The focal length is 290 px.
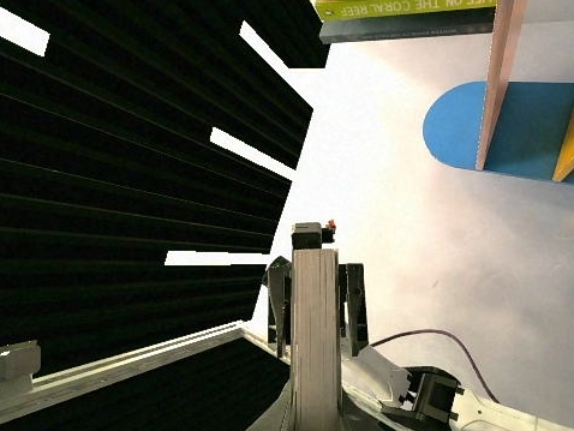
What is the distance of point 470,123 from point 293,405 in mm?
678

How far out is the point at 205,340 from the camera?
866mm

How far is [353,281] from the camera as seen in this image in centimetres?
36.2

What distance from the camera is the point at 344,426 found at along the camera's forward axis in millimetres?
126

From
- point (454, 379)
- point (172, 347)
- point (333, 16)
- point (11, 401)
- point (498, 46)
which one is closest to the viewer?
point (498, 46)

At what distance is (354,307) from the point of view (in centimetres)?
33.1

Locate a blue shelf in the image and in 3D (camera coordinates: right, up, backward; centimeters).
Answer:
(510, 133), at (46.1, 16.4, -56.1)

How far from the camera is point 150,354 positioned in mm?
728

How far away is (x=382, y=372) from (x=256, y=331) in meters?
0.561

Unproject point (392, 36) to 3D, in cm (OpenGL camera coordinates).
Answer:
(13.0, 21.6, -34.8)

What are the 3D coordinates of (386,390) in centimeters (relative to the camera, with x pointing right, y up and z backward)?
(17.6, -30.7, -48.9)

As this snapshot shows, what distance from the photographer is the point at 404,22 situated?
332 mm

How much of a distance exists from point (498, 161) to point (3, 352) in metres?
0.950

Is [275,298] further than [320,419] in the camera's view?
Yes

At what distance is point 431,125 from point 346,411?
0.668 m

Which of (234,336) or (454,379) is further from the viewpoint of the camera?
(234,336)

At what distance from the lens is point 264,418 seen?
0.442 ft

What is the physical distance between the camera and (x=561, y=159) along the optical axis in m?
0.487
